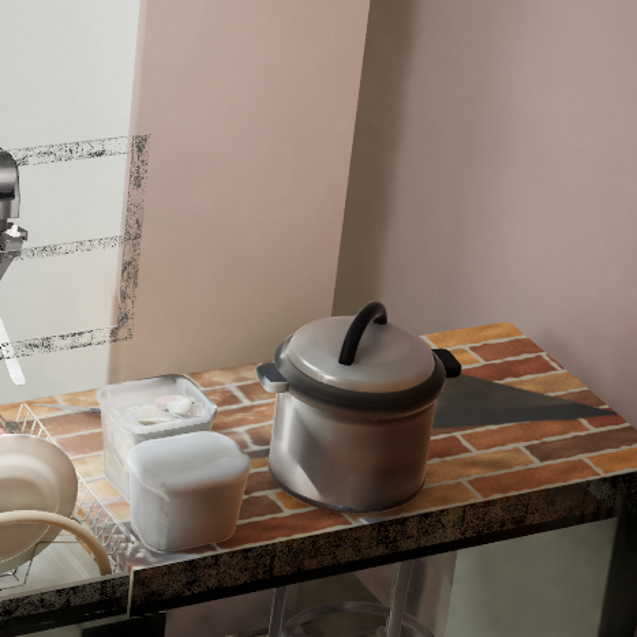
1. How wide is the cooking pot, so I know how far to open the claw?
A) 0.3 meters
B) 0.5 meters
A
